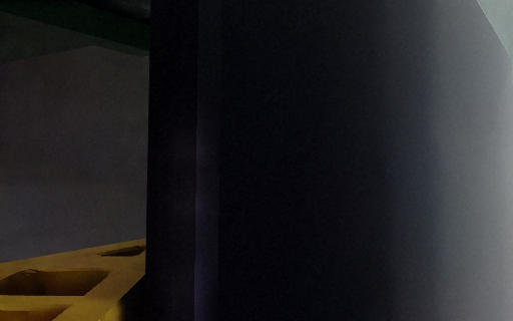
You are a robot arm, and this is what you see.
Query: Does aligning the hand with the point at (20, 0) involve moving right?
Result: no
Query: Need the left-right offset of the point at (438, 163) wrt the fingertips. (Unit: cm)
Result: That's 2.4 cm right.
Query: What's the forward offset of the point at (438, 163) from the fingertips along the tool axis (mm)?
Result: That'd be 40 mm.
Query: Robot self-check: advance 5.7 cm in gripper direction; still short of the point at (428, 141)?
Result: no
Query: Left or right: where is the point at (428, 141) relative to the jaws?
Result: From what I can see, right.
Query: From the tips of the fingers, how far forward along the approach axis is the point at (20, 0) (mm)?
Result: About 263 mm.
